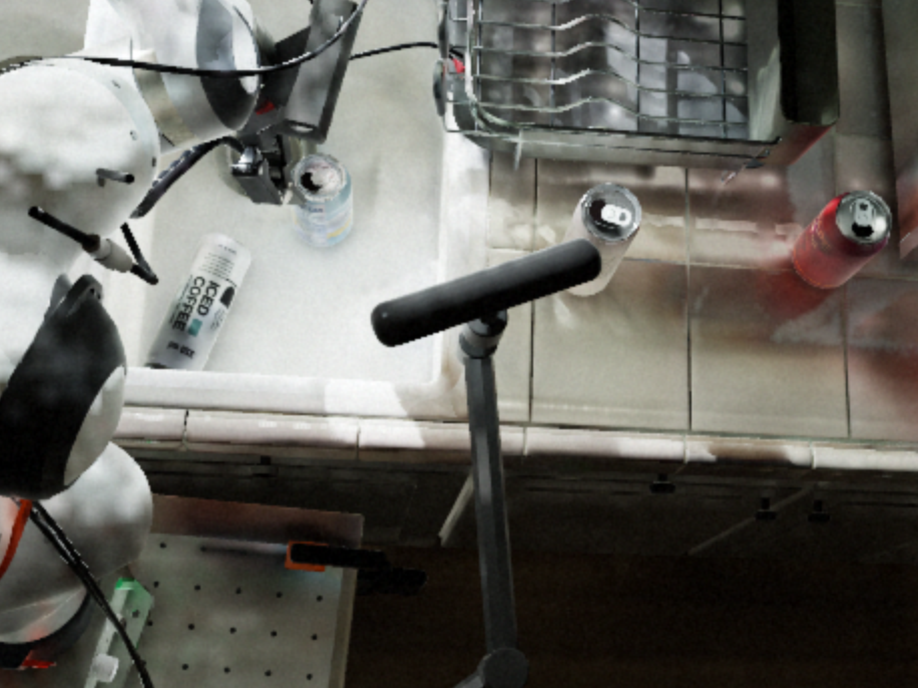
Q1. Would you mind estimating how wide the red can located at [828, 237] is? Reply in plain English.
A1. Close to 0.2 feet.

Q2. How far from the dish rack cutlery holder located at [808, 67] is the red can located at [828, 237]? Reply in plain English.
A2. Close to 0.6 feet.

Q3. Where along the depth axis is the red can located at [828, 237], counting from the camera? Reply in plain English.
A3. Roughly 4.2 feet.

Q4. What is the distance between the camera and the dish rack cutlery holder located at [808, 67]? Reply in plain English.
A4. It's 4.4 feet away.

